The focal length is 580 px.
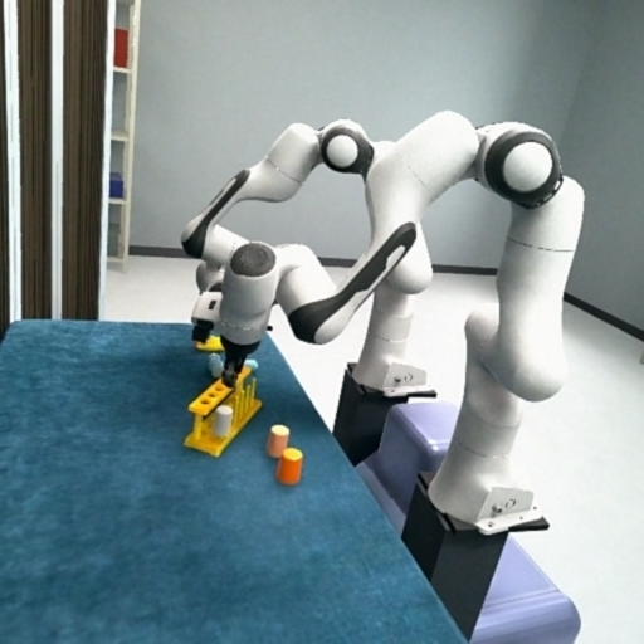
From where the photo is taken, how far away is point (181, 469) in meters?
1.094

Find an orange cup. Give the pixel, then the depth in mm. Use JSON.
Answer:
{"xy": [291, 467], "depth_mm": 1097}

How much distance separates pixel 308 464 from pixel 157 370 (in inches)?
19.41

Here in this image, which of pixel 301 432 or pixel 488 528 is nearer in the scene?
pixel 488 528

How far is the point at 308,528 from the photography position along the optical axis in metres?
1.006

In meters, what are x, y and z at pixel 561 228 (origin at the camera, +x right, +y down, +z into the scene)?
(0.370, -0.145, 0.896)

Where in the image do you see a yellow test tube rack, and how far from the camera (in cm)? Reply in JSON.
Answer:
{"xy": [200, 439], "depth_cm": 117.0}

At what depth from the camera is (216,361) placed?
4.796 feet

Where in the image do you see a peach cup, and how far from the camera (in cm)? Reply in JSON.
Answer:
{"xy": [276, 445], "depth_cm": 117.1}

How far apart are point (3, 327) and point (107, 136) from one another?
3.722 ft

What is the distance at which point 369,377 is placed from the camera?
1.526 metres

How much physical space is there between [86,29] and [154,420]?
1.535 metres

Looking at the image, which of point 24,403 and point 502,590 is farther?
point 502,590

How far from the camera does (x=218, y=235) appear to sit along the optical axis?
1.422 meters

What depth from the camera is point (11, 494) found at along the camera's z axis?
0.960 meters

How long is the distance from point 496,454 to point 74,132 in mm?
1812

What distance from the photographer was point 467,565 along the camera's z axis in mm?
1122

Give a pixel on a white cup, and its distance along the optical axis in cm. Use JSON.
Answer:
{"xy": [222, 429], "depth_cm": 115.5}

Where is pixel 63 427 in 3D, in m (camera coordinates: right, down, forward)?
(-0.515, 0.209, 1.156)

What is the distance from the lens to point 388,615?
0.864m

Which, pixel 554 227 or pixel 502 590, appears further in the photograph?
pixel 502 590
